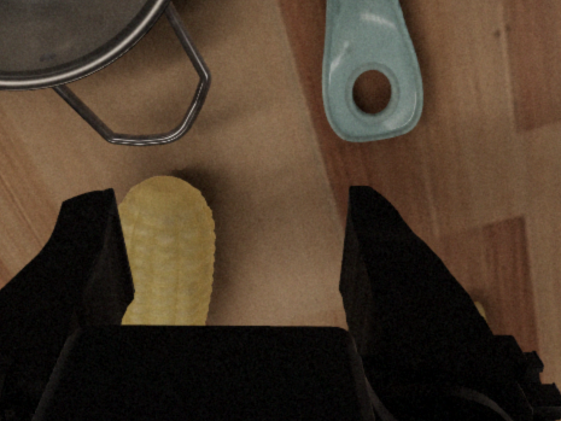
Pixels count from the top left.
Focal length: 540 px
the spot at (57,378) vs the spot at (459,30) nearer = the spot at (57,378)
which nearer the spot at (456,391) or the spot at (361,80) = the spot at (456,391)
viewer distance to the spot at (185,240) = 15.6 centimeters
